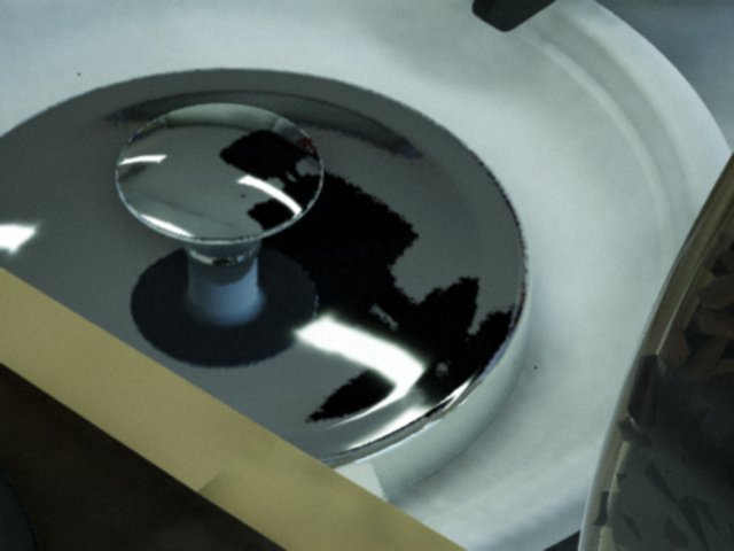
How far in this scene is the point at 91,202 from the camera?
58.4cm

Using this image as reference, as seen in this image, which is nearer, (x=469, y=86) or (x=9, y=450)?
(x=9, y=450)

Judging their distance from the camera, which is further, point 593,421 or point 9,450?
point 593,421

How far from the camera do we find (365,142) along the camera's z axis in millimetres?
601

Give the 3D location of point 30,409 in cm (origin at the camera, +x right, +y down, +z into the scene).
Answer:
(-3.6, 1.4, 29.8)

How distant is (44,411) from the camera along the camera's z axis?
0.975 ft

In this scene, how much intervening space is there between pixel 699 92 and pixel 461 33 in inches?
2.24

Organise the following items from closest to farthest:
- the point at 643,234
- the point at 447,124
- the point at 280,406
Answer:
the point at 280,406, the point at 643,234, the point at 447,124

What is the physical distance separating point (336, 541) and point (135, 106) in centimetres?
33.5

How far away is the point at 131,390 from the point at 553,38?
34.3 centimetres

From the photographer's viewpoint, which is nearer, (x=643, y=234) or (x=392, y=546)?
(x=392, y=546)

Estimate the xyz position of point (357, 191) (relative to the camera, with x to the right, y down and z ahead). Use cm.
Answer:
(-0.2, -1.8, 58.8)

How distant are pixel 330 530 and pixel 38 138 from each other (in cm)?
32.8

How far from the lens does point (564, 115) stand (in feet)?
2.049

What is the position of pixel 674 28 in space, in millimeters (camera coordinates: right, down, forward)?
(73, -59, 665)

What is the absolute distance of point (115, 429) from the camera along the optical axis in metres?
0.298

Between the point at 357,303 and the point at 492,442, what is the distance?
1.54 inches

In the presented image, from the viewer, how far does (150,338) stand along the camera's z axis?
1.821ft

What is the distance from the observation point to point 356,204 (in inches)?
23.03

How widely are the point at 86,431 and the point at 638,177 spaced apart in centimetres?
32.2

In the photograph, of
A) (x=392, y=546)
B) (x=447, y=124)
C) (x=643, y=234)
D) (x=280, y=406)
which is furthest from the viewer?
(x=447, y=124)

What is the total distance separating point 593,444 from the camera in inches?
20.95

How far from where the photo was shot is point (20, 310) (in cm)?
31.1
